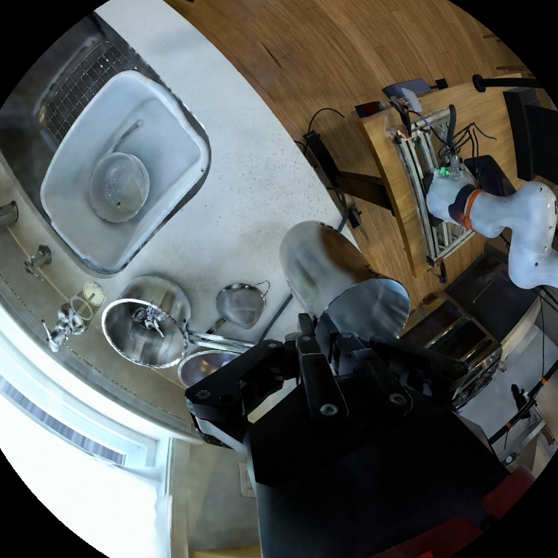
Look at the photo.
The steel pot near 118,314 is at a depth of 386 millimetres.
In this image, the depth of the white basin near 66,208 is roughly 352 millimetres.
The range from the camera to the small metal strainer near 250,301 is 430 millimetres.
From the viewpoint, the clear soap pump bottle near 94,299 is farther than the spot at pixel 272,490 by approximately 321 millimetres.
